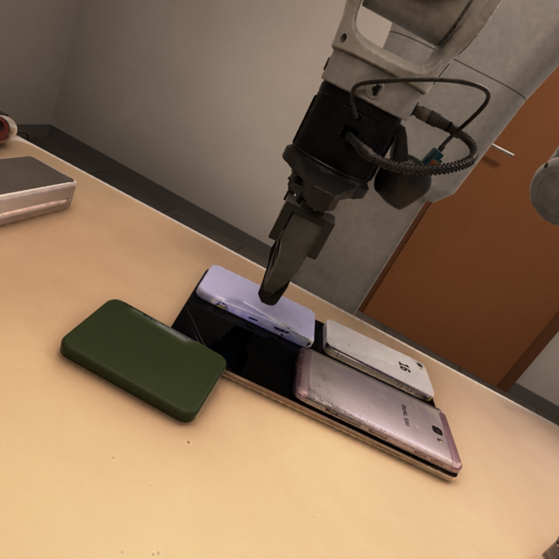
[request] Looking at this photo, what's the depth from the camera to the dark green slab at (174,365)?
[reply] 12.6 in
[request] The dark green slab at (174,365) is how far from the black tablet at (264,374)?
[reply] 3.1 in
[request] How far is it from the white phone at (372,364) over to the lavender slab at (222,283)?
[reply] 6.2 in
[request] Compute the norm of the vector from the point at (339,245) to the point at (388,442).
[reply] 12.6 in
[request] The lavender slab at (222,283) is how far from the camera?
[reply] 17.8 in
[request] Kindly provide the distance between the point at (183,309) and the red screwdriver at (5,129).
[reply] 12.2 in
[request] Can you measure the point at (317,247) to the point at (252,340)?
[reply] 3.9 in
